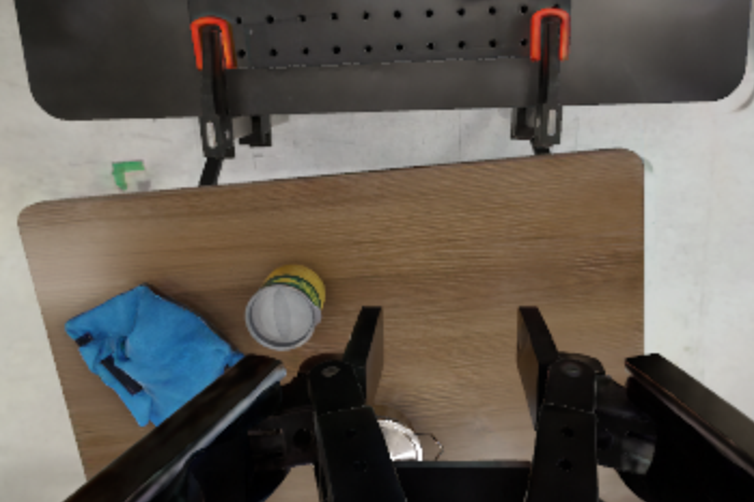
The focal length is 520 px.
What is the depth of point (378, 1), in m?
0.406
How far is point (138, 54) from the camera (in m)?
0.422
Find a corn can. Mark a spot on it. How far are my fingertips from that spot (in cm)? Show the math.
Where the fingertips would meet: at (450, 325), depth ~ 17.8 cm
Corn can: at (311, 279), depth ~ 51.7 cm
Forward = object depth - fingertip depth = 51.7 - 17.8 = 33.9 cm
Right of the fingertips ~ -12.6 cm
Down from the fingertips ~ 4.1 cm
Distance = sqrt(forward**2 + right**2 + down**2) = sqrt(33.9**2 + (-12.6)**2 + 4.1**2) = 36.4 cm
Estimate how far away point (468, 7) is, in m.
0.409
